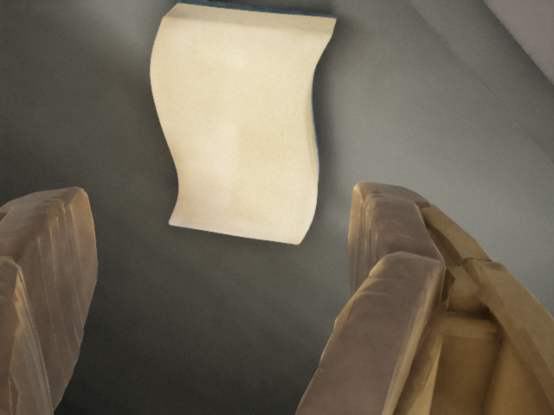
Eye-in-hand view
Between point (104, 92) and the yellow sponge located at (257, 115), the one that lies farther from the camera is point (104, 92).
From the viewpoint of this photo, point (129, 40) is 266 millimeters away.
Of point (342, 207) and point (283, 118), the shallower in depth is point (283, 118).
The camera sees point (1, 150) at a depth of 315 millimeters.
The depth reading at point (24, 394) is 62 millimeters.
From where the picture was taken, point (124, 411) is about 449 millimeters away.
